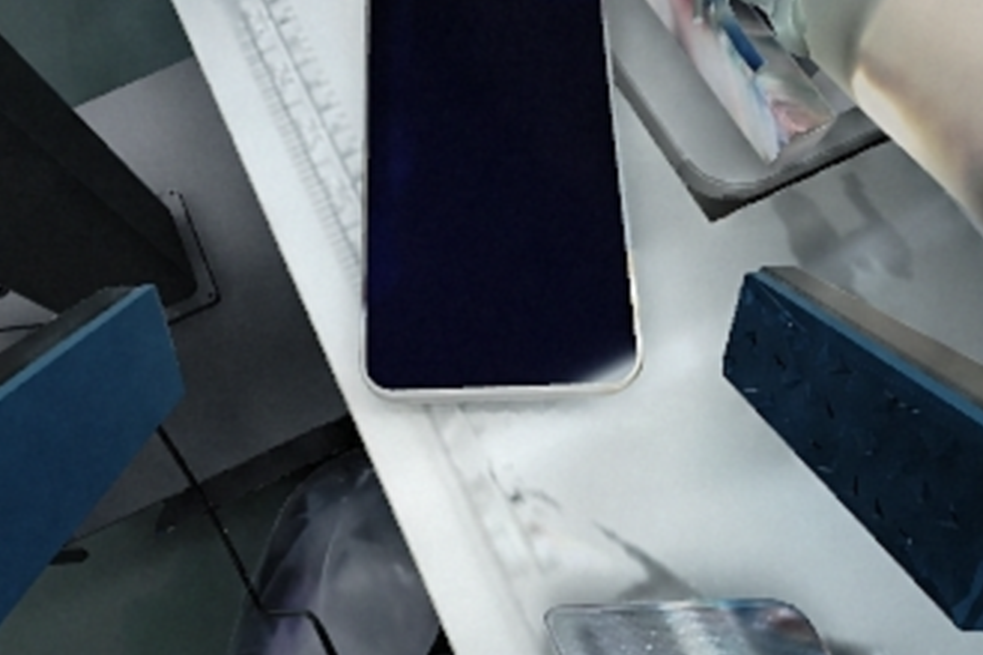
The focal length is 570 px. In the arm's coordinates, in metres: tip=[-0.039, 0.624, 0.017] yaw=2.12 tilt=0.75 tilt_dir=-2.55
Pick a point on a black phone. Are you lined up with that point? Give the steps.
Black phone: at (470, 225)
Spot straight below the gripper: (458, 410)
Gap right in the picture ≈ 0.004 m
Gap up in the picture ≈ 0.051 m
Picture right, in the arm's axes = (cos(yaw), sin(yaw)) = (cos(2.12), sin(2.12)) = (-0.522, 0.853)
Picture up, in the arm's axes = (-sin(yaw), cos(yaw)) = (-0.853, -0.522)
Move = gap right · picture right + gap up · picture up = 0.004 · (-0.522, 0.853) + 0.051 · (-0.853, -0.522) = (-0.046, -0.023) m
New position = tip + move = (-0.039, 0.624) + (-0.046, -0.023) = (-0.085, 0.601) m
Distance to move = √((-0.046)² + (-0.023)²) = 0.051 m
Lined up (within 0.02 m)? 0.051 ≥ 0.02, so no
